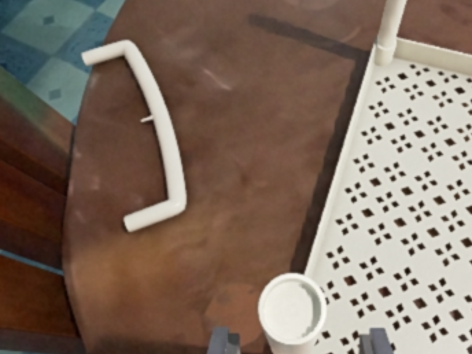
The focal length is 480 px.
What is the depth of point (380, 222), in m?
0.379
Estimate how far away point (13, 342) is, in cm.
33.1
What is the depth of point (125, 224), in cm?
37.7
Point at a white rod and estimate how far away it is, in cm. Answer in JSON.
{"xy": [290, 327], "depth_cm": 11.0}
